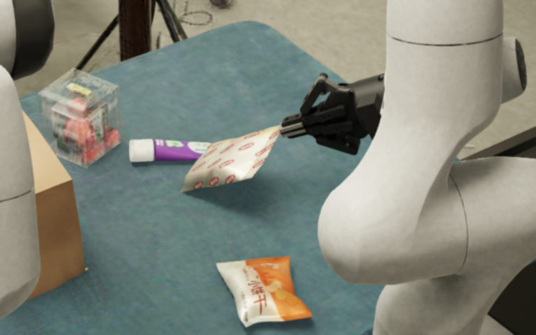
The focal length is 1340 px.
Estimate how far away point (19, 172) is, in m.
1.02
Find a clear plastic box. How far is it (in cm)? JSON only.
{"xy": [75, 102], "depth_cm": 190.9}
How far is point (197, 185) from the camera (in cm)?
188.5
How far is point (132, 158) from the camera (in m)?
1.94
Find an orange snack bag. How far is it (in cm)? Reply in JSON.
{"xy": [255, 289], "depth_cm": 170.5}
